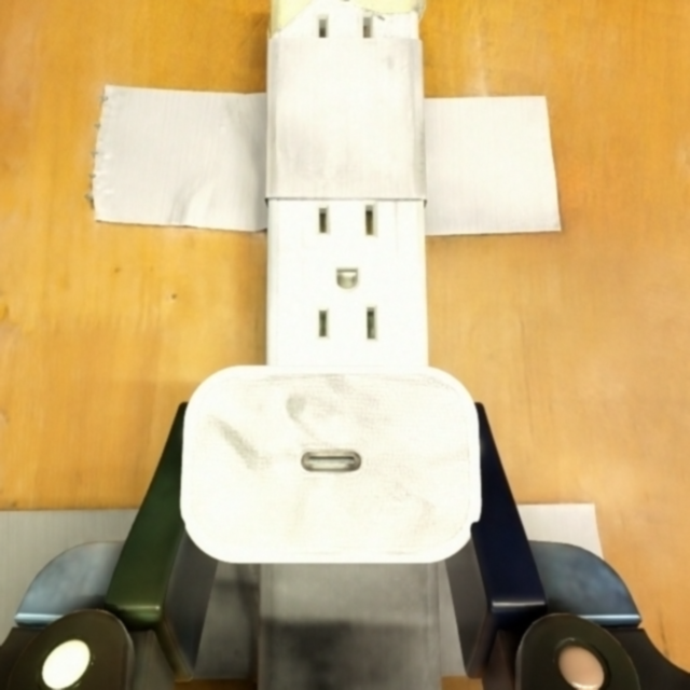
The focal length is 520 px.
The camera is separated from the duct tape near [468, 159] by 17 centimeters.
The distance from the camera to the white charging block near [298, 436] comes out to 7 centimeters.
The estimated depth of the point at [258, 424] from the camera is 7 centimeters.
